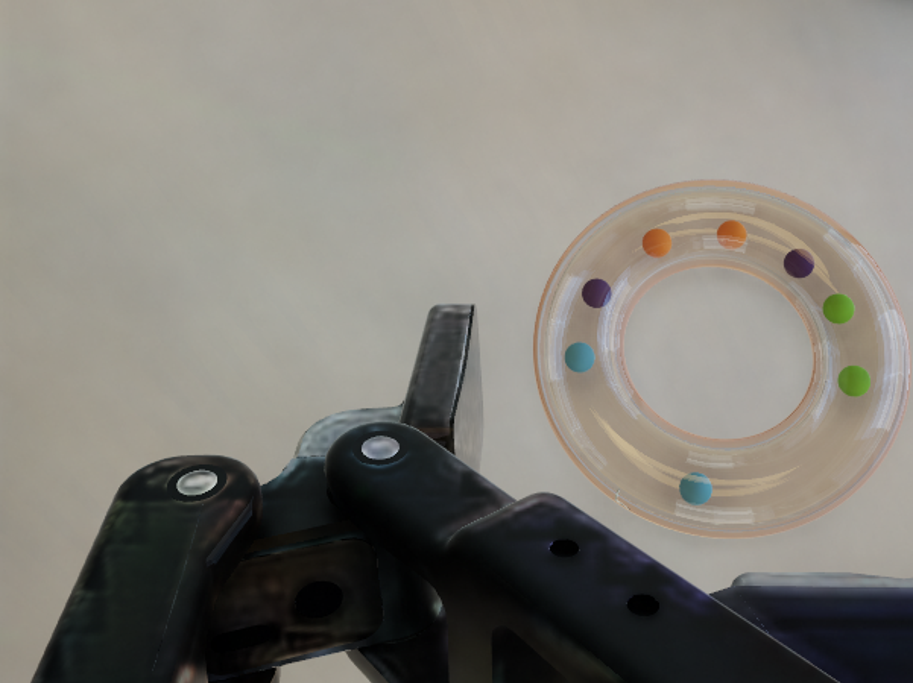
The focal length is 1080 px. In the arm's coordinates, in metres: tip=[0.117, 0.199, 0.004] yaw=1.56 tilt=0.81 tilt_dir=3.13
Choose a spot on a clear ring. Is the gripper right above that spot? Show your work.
Clear ring: pixel (652, 248)
Where the gripper would land: (701, 446)
Error right in the picture ≈ -0.009 m
Error up in the picture ≈ 0.041 m
Picture right, in the arm's axes = (cos(yaw), sin(yaw)) = (cos(1.56), sin(1.56)) = (0.011, 1.000)
Picture up, in the arm's axes = (-sin(yaw), cos(yaw)) = (-1.000, 0.011)
Move = error right × picture right + error up × picture up = -0.009 × (0.011, 1.000) + 0.041 × (-1.000, 0.011) = (-0.041, -0.009) m
New position = tip + move = (0.117, 0.199) + (-0.041, -0.009) = (0.076, 0.190) m
Distance to move = √((-0.041)² + (-0.009)²) = 0.042 m
Lined up (within 0.02 m)? 0.042 ≥ 0.02, so no
